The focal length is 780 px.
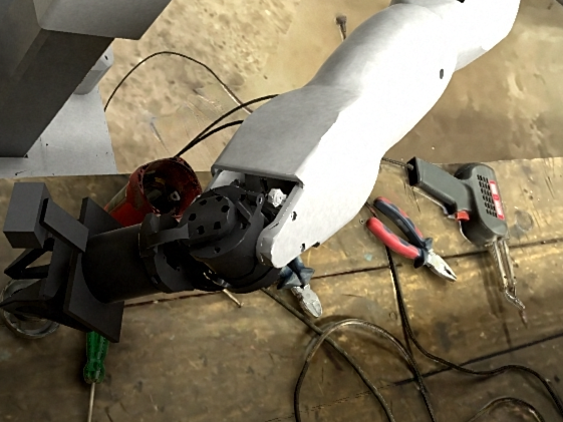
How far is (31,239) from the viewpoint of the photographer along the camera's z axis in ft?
1.805

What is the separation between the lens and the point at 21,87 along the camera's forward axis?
4.167 ft

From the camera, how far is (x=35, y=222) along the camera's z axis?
545 millimetres

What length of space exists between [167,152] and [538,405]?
1.210 meters

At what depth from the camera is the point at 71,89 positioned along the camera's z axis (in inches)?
52.00

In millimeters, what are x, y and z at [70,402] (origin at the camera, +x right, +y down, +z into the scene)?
(-198, 180, 728)

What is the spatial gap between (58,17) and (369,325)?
60.5 cm

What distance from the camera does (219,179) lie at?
2.028 feet

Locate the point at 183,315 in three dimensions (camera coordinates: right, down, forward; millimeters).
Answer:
(-106, 113, 837)

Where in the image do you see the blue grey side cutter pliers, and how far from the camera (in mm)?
(296, 275), 935 mm

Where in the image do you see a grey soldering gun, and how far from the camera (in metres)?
(458, 195), 1.159 metres

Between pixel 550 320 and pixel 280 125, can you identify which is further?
pixel 550 320

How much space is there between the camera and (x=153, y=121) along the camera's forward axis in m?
2.047

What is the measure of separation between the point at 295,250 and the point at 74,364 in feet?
0.967

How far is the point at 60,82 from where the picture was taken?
1.289m

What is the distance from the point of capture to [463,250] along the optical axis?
116.5 centimetres

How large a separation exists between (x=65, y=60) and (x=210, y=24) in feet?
3.749

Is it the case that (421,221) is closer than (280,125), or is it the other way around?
(280,125)

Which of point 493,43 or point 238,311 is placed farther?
point 238,311

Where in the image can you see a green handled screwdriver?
[93, 353]
